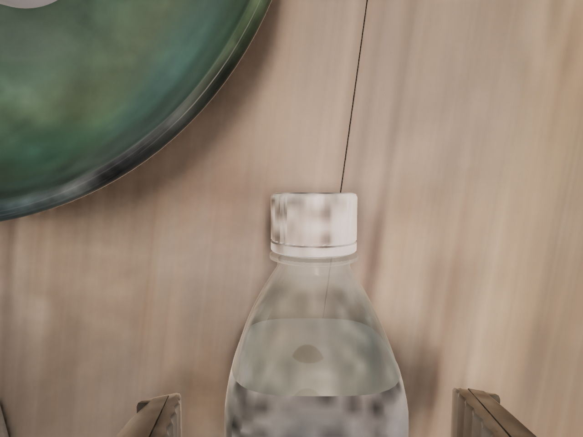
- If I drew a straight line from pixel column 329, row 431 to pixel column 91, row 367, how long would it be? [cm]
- 11.5 cm.
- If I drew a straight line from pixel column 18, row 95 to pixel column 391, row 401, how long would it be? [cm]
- 16.8 cm.
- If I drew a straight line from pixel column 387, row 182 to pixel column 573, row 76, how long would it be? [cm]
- 8.8 cm.
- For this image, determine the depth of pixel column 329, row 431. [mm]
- 85 mm.
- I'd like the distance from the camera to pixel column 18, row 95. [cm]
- 12.3 cm.
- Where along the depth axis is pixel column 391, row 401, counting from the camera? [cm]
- 8.8 cm.
